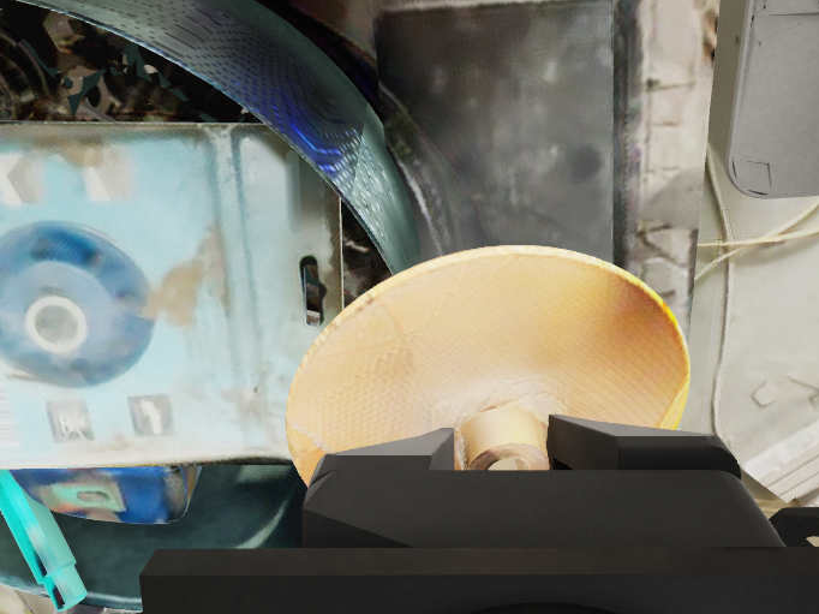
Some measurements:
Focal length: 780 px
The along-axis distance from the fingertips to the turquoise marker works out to 0.13 meters.
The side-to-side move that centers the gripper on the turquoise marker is 0.20 meters left.
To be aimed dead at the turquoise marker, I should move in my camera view down.
